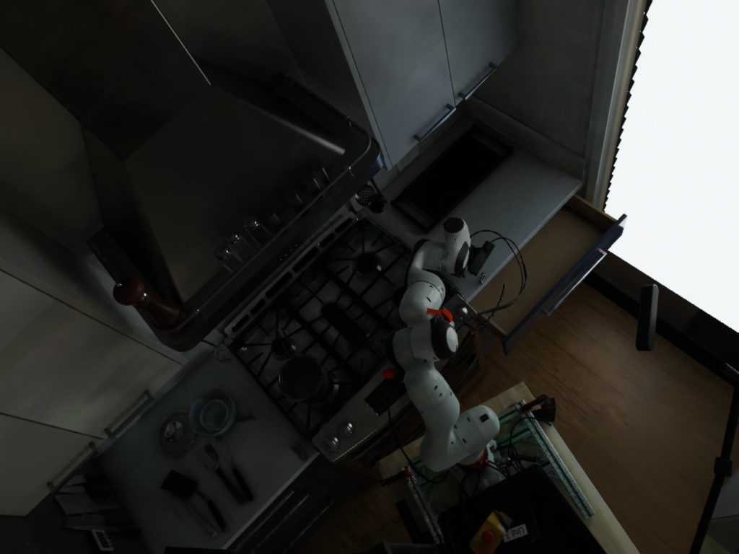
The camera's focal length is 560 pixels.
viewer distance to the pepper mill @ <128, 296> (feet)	4.0
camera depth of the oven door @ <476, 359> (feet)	8.0
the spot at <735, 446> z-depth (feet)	8.0
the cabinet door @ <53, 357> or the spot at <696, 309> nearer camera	cabinet door @ <53, 357>
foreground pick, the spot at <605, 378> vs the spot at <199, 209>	spot at <199, 209>
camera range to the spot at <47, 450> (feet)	5.0
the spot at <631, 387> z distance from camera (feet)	8.7
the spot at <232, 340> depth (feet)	7.4
